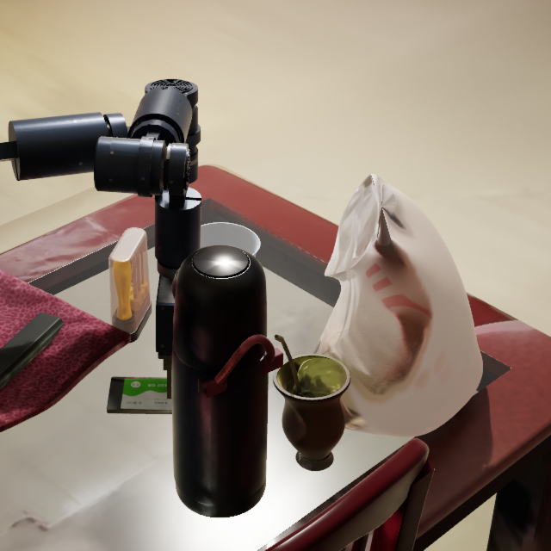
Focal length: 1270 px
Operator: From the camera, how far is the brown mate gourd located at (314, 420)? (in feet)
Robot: 5.1
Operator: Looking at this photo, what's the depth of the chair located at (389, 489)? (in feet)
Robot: 4.0
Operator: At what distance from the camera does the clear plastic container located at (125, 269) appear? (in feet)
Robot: 5.8
